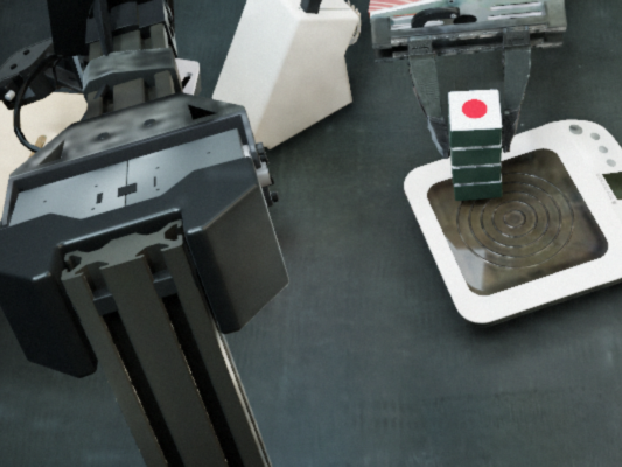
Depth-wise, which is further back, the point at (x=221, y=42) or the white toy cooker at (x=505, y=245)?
point at (x=221, y=42)

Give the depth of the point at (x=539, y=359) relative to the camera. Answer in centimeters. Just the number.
71.4

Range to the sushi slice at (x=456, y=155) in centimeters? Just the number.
69.9

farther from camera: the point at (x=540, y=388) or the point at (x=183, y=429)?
point at (x=540, y=388)

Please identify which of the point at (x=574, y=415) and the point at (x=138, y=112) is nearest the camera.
point at (x=138, y=112)

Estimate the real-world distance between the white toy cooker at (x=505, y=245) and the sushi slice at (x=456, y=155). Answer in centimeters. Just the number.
8.6

